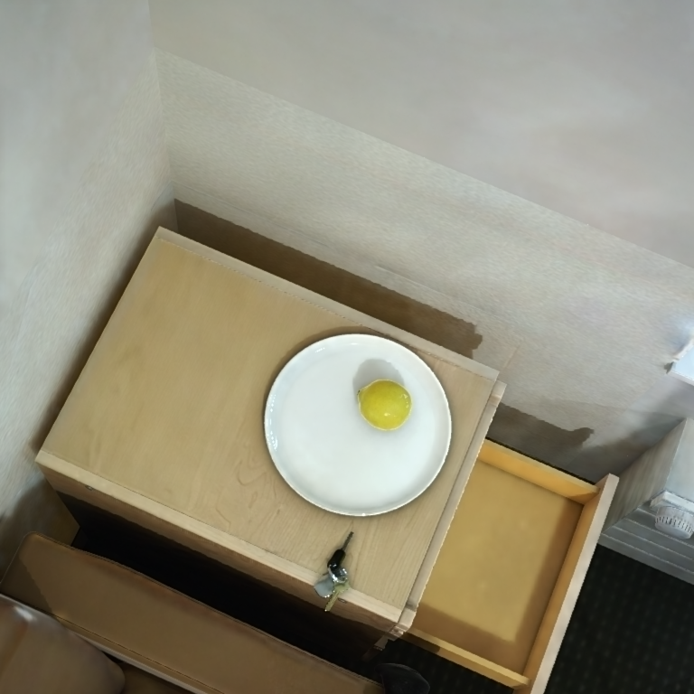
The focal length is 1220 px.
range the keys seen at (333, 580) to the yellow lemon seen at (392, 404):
0.25 meters
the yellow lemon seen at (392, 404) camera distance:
1.69 meters
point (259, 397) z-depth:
1.74 meters
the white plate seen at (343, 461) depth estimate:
1.72 meters
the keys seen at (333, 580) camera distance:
1.66 meters
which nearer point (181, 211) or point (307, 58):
point (307, 58)
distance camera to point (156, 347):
1.76 meters
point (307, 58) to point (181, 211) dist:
0.63 meters
